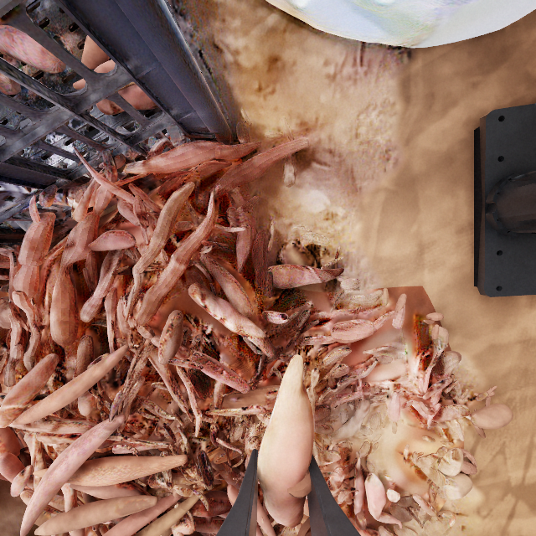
I need the width of the root at (287, 477).
A. 2.5 cm
B. 5.3 cm
C. 1.1 cm

A

depth of the root at (287, 477)
A. 17.5 cm
B. 10.2 cm

B

Tell me the actual length of the root at (287, 477).
A. 3.9 cm
B. 7.7 cm

B

